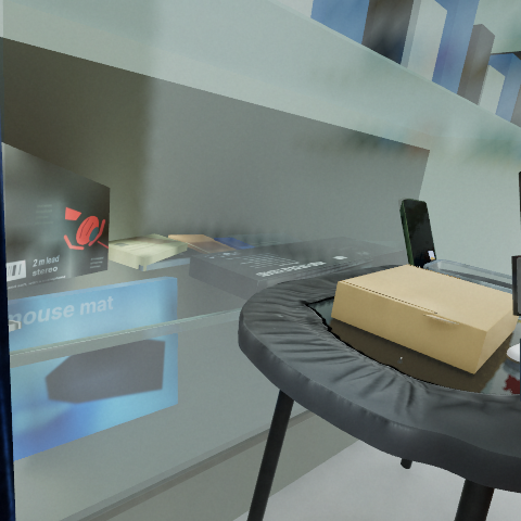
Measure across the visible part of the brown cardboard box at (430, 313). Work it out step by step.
Actual size ≈ 19.4 cm
Opposite edges: (337, 282), (506, 338)
Apparent size = √((506 - 337)² + (338 - 282)²) = 178 px
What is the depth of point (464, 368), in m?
0.388
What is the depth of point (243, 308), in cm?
45.7
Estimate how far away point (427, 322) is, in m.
0.406
